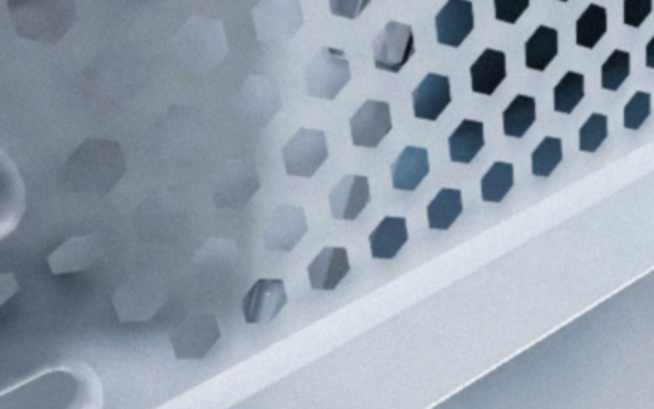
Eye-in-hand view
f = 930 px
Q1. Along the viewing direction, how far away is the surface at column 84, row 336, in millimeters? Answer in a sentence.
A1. I'd say 77 mm.

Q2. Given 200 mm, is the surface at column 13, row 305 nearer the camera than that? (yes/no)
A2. Yes

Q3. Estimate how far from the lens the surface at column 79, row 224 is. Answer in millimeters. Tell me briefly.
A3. Close to 74 mm.

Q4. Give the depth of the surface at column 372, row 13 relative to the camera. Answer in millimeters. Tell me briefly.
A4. 83 mm from the camera.

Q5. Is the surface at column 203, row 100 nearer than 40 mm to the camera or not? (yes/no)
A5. No

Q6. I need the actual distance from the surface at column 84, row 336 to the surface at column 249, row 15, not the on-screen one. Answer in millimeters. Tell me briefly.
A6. ~30 mm

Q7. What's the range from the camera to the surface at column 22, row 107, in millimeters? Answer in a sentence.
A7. That's 69 mm.

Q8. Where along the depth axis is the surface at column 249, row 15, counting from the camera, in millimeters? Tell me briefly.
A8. 77 mm from the camera.

